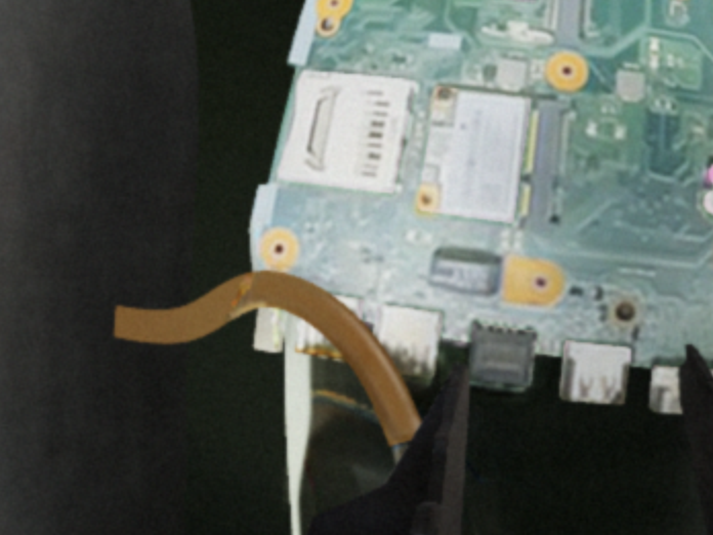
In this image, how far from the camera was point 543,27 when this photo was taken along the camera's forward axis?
11.7cm

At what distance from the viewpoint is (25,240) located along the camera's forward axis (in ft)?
0.501

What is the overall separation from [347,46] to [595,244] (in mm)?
77

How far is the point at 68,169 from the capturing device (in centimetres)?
16.9

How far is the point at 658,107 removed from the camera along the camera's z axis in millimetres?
108

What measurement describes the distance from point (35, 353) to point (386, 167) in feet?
0.418

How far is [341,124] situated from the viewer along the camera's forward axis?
126 millimetres

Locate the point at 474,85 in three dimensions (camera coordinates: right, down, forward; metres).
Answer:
(0.027, -0.042, 0.120)

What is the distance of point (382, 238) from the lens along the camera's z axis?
4.88 inches

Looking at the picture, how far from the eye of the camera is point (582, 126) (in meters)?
0.113

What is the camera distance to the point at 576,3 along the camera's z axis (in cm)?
11.5

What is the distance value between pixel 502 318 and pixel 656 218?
4.1 centimetres

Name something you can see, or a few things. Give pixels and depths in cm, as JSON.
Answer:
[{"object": "green laptop motherboard", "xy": [609, 162], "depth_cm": 11.1}, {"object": "heat pipe", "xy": [226, 308], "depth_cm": 12.6}]

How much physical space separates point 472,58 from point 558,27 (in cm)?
2.3

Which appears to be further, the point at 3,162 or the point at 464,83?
the point at 3,162

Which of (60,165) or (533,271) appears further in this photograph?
(60,165)

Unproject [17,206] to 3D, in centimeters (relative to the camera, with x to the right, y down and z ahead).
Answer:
(-10.5, -1.3, 14.8)

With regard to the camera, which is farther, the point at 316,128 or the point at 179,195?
the point at 179,195
